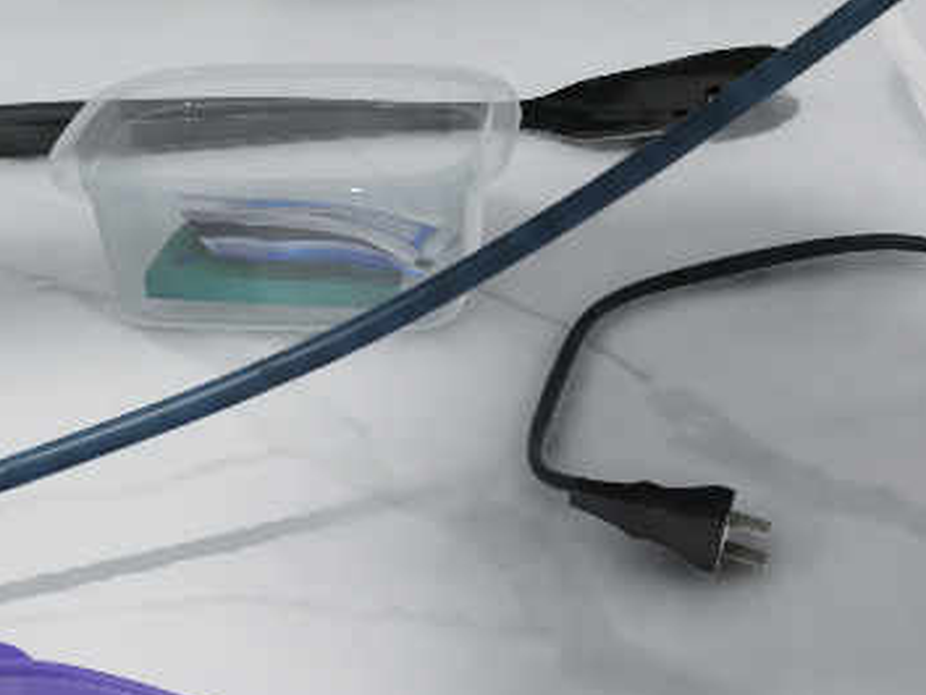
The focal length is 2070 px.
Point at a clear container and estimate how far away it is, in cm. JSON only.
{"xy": [221, 171], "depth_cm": 77.0}
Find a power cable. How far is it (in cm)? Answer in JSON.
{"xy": [169, 418], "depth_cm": 55.2}
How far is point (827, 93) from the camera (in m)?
0.870
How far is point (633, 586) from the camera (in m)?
0.562
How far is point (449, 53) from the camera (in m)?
0.942
